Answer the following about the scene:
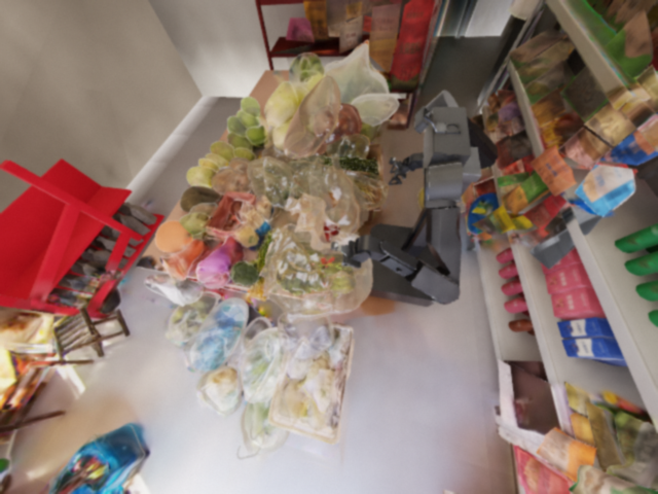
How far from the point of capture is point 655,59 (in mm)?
857

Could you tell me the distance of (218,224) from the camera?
46.10 inches

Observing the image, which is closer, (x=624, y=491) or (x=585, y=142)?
(x=624, y=491)

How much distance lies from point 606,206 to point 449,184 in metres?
0.869

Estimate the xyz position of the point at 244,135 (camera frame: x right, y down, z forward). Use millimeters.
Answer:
(-643, -846, 1536)

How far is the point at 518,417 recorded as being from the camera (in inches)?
45.84

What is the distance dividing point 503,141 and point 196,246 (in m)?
2.341

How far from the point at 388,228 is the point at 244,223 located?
1194mm

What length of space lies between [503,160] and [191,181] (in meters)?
2.298

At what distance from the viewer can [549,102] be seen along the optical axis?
1.266 meters

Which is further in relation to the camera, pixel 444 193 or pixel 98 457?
pixel 98 457

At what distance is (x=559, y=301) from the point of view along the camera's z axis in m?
1.110

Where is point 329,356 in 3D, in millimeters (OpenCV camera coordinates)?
(4, 752, 1392)

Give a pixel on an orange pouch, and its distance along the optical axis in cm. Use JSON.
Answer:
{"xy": [571, 450], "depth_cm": 83.1}

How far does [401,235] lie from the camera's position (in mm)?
1736

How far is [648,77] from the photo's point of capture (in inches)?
31.54

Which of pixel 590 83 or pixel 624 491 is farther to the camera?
pixel 590 83

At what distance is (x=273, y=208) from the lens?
1.240m
